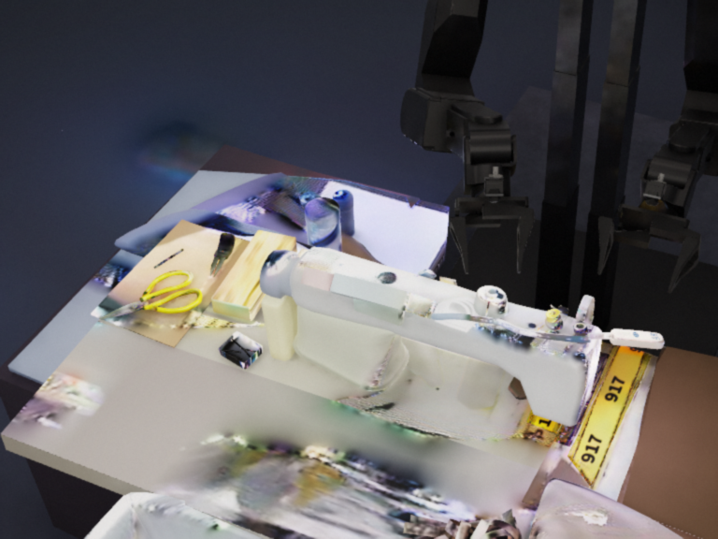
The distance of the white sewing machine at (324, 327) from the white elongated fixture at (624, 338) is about 0.5m.
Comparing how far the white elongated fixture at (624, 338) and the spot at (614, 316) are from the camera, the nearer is the white elongated fixture at (624, 338).
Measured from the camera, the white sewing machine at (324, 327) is 1.9m away.
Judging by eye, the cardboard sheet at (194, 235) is 2.3m from the camera.
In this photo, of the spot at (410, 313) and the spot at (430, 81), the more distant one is the spot at (430, 81).
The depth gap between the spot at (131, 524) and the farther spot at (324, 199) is 0.6m.
